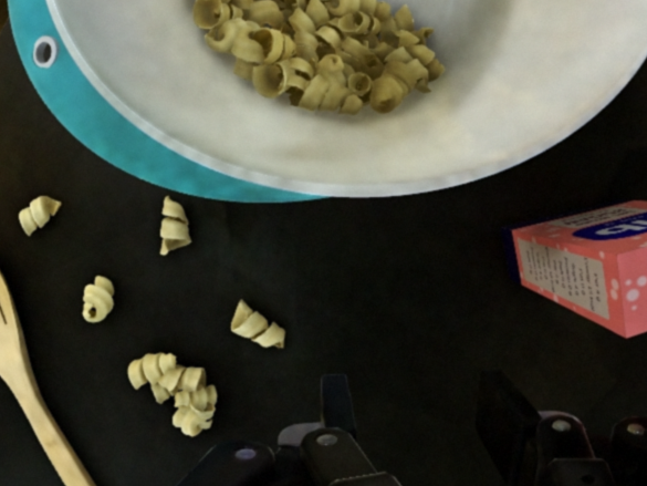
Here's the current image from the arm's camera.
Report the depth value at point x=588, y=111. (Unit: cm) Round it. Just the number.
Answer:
19
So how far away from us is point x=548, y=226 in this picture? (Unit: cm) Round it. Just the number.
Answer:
31
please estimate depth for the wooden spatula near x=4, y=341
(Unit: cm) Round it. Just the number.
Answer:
36
